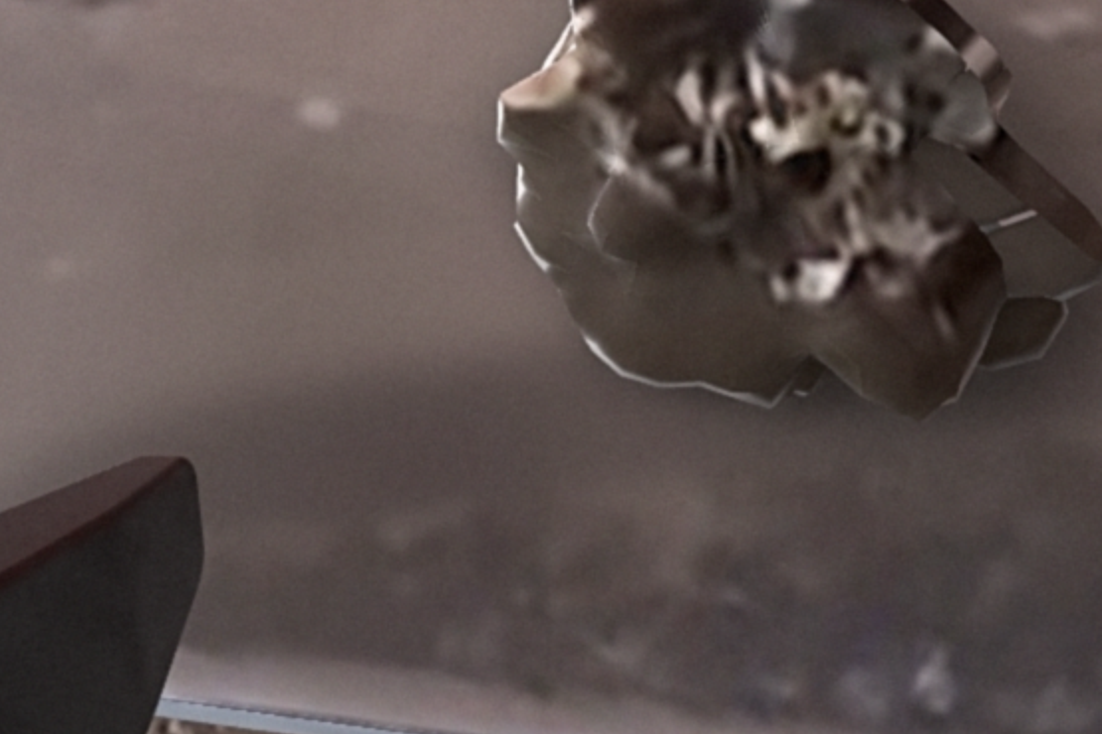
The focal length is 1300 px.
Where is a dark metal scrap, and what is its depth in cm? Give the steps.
Location: (771, 229)
Edge pixels: (544, 64), (1066, 317)
Size in the image = sqrt((1066 - 544)^2 + (317 - 64)^2) = 580 px
True size: about 10.4 cm
Distance = focal length * true size / size in the image = 1300 * 10.4 / 580 = 23.3 cm
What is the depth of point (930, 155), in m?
0.22
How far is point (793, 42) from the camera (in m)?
0.22
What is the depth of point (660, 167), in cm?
22.6
